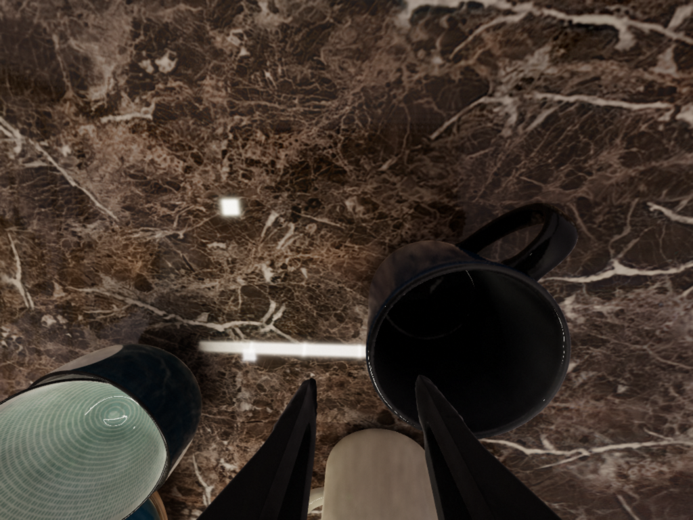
Q: Could you work out how far sideways the hand needs to shift to line up with the dark blue bowl at pixel (152, 372)? Use cm.
A: About 15.1 centimetres to the left.
Q: Could you work out how far sideways the hand needs to shift to line up with the dark blue mug at pixel (466, 335)? Use cm.
A: About 8.0 centimetres to the right.
Q: Could you work out how far sideways the hand needs to shift to line up with the spot at pixel (282, 340)? Use cm.
A: About 6.5 centimetres to the left.
